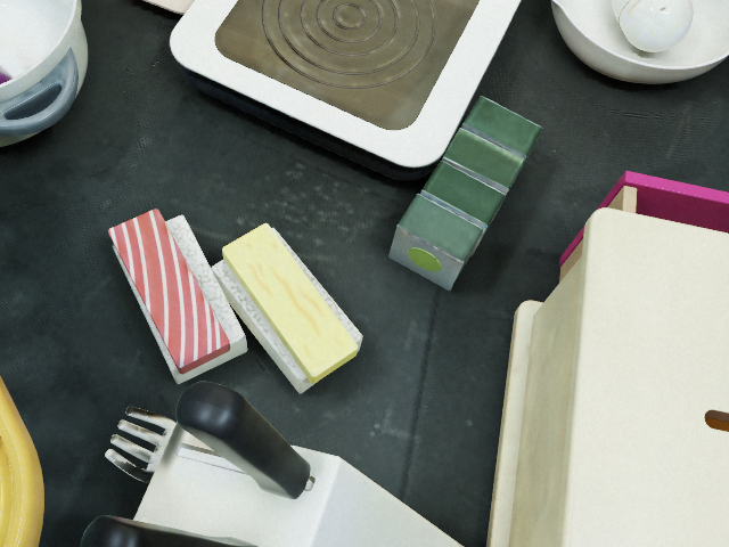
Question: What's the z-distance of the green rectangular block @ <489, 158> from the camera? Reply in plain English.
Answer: Around 15.6 inches.

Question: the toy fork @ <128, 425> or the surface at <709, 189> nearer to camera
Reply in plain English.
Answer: The toy fork @ <128, 425>.

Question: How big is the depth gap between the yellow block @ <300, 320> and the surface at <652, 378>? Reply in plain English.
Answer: Depth difference is 3.0 inches.

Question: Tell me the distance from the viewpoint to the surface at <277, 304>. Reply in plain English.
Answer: Roughly 14.1 inches.

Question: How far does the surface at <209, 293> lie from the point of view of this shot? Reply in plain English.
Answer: Somewhere near 14.6 inches.

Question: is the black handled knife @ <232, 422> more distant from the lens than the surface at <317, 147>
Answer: No.

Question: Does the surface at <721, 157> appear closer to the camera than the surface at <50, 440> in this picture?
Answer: No.

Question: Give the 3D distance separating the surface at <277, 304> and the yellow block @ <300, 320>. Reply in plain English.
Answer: My estimate is 0.5 inches.

